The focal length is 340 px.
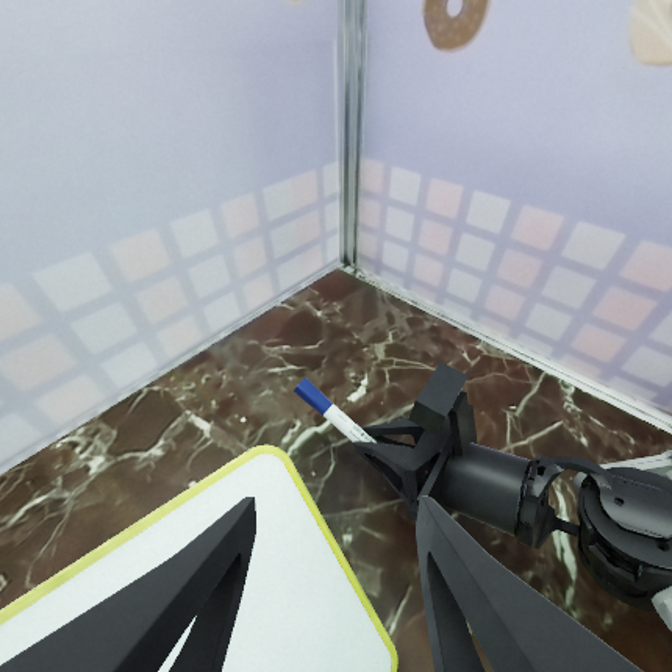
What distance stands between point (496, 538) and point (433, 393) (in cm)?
22.8

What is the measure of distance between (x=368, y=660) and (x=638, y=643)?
244mm

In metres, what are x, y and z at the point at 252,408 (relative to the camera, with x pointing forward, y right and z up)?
(0.462, -0.111, -0.100)

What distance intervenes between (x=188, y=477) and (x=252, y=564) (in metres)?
0.204

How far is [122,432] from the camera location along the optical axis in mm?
439

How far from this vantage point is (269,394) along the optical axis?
47.9 cm

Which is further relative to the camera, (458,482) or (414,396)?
(414,396)

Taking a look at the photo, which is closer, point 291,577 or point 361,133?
point 291,577

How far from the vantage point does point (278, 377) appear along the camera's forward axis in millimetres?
501

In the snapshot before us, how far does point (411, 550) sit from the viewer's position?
33.2 cm

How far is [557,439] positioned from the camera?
42.0 centimetres

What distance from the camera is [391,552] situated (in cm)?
33.2

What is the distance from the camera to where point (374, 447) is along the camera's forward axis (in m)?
0.308

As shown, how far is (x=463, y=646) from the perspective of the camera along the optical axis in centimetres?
7.4

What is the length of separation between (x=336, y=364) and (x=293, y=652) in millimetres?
341

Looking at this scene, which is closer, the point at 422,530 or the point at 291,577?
the point at 422,530

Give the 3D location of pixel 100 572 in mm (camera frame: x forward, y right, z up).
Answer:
(193, -131, -134)

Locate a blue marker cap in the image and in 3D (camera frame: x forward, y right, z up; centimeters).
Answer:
[324,405], at (34.2, -1.1, -7.2)
